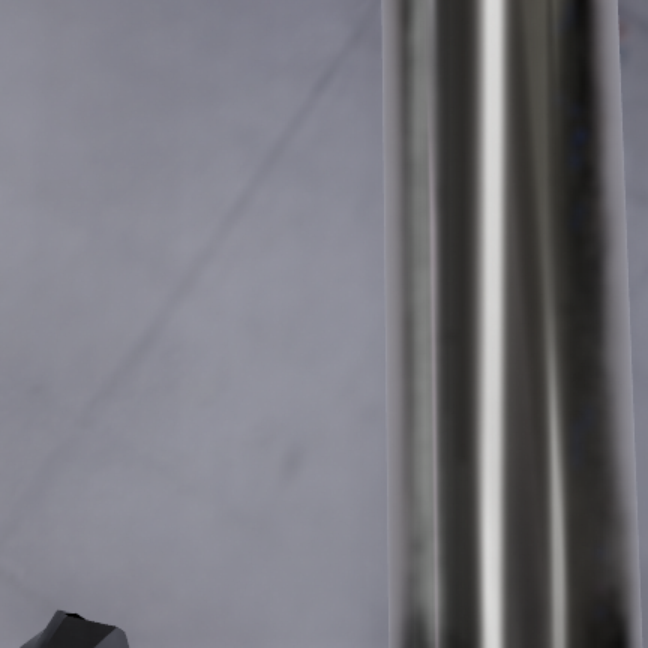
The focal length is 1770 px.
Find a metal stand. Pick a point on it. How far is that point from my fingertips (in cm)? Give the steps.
Where the fingertips would meet: pixel (509, 596), depth ≈ 13.8 cm
Metal stand: pixel (462, 213), depth ≈ 13.1 cm
Ahead = object depth − fingertip depth = 13.1 − 13.8 = -0.7 cm
Right of the fingertips ≈ -0.3 cm
Down from the fingertips ≈ -3.0 cm
Straight-line distance = √(ahead² + right² + down²) = √((-0.7)² + (-0.3)² + (-3.0)²) = 3.1 cm
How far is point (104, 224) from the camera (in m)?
0.215
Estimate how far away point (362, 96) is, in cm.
21.9
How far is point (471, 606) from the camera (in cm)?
12.6
